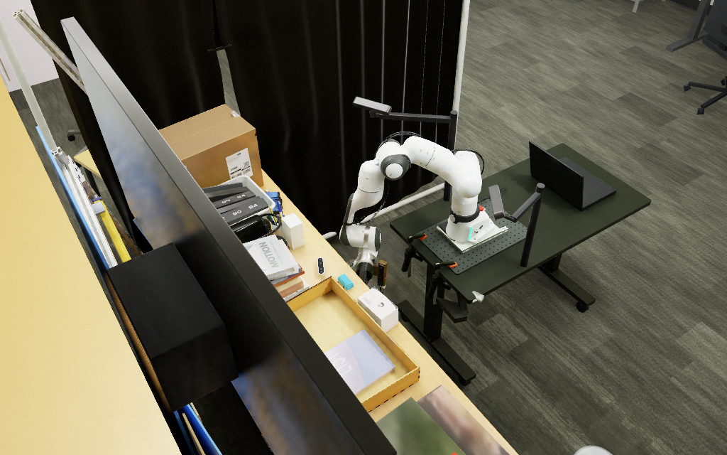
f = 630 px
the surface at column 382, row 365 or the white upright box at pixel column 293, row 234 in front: The surface at column 382, row 365
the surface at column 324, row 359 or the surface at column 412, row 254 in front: The surface at column 324, row 359
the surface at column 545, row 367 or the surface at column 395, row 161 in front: The surface at column 395, row 161
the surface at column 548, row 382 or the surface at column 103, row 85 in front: The surface at column 103, row 85
